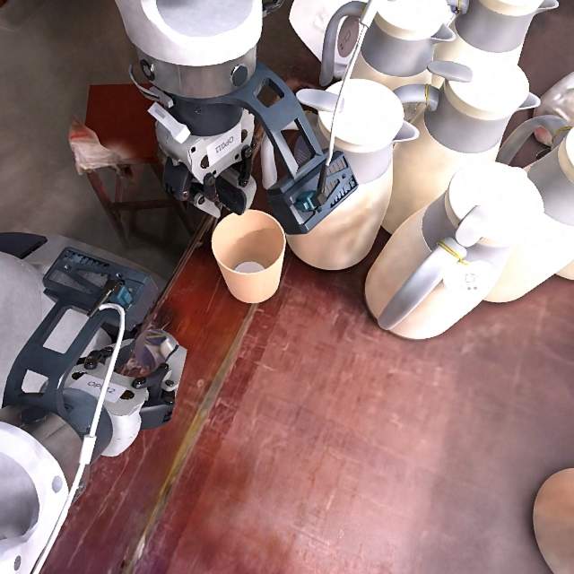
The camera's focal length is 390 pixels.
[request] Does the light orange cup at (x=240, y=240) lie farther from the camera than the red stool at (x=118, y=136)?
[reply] no
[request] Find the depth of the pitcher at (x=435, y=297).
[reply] 45.1cm
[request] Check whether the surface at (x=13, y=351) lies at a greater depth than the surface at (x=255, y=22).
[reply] yes
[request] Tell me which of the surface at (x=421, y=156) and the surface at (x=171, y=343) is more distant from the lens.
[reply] the surface at (x=421, y=156)
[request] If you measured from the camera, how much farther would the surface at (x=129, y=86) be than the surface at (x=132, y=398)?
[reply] 78.7cm
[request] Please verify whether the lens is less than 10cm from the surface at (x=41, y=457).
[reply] no
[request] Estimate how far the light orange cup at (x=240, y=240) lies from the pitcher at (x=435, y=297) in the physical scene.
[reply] 27.3cm
